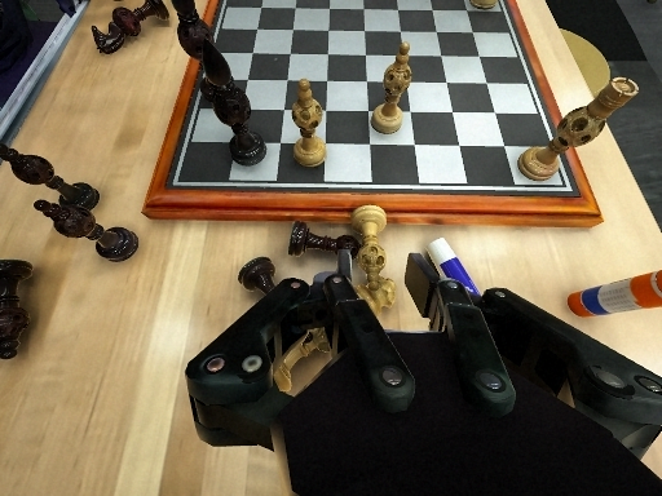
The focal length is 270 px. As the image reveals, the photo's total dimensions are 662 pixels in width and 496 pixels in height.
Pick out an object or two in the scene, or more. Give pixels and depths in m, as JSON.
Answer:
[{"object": "dark chessman", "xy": [299, 230], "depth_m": 0.198}, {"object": "light pawn", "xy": [375, 258], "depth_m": 0.183}, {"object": "orange glue stick", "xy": [582, 304], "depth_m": 0.195}]

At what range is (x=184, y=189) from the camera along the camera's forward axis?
0.220 meters

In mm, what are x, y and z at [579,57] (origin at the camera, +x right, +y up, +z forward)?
(724, 555, 784)

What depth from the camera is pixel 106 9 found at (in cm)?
34.0

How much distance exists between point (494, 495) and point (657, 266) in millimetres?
309

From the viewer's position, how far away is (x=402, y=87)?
20.3cm

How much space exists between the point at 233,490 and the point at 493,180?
0.948 feet

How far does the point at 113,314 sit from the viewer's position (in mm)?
202

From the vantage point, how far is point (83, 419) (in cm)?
17.8

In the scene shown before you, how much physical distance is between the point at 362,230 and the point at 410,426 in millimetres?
154

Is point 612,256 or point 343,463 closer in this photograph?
point 343,463

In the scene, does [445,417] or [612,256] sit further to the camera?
[612,256]

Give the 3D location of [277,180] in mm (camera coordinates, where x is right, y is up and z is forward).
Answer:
(-44, 56, 224)

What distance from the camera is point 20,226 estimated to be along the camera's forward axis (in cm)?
22.9

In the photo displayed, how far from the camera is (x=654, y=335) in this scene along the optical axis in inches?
7.85

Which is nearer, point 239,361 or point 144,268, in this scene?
point 239,361

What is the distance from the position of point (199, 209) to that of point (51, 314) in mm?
132

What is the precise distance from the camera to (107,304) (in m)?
0.205
